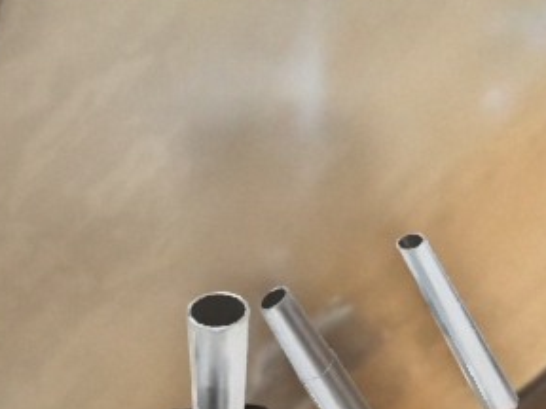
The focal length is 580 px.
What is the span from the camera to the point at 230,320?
0.293ft

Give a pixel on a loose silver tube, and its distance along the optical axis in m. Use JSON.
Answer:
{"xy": [289, 324], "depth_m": 0.118}

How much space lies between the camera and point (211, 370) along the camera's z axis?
8.4 cm

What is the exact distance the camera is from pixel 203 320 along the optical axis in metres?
0.09

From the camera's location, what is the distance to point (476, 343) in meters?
0.12
